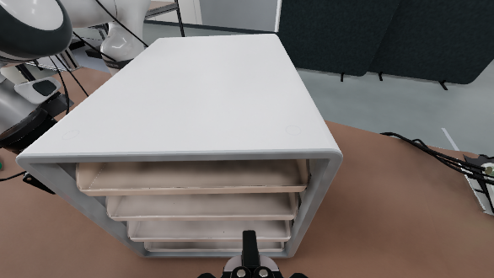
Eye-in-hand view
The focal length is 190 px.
The gripper's vertical error to the white drawer cabinet at pixel <189, 141>, expressed in its own frame, is 7.9 centimetres up.
The gripper, to aim squarely at point <303, 99>, must move in the image up.
To point right at point <51, 2>, I need to shift 25.1 centimetres to the left and 24.2 centimetres up.
Per the wrist feed, pointing the jaws at point <375, 248> needs a move down.
